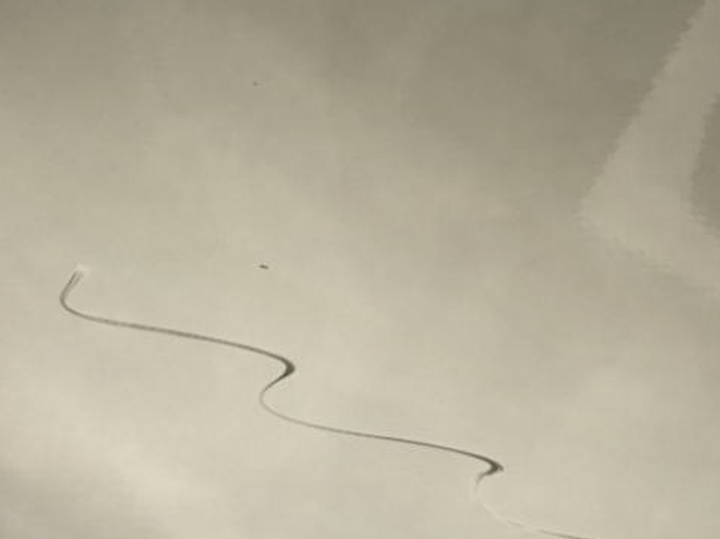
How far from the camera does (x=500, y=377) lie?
0.406 meters

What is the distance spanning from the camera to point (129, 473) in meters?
0.628

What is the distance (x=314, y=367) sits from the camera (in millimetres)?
454

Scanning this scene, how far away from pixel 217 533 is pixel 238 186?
0.296 m

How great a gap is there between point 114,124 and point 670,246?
140 millimetres

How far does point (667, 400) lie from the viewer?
0.375 metres

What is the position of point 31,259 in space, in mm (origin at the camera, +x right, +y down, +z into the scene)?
(-98, -3, 481)

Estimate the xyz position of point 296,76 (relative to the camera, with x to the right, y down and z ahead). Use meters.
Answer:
(-0.013, -0.039, 0.330)

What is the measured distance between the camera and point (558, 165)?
31.3cm

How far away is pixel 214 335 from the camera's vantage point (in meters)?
0.467

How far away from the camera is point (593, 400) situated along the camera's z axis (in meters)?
0.393

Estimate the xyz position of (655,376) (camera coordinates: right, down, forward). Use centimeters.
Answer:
(6.9, 2.5, 36.8)

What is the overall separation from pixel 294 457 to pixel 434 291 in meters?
0.161

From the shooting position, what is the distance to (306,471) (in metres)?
0.534

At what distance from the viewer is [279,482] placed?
0.556m
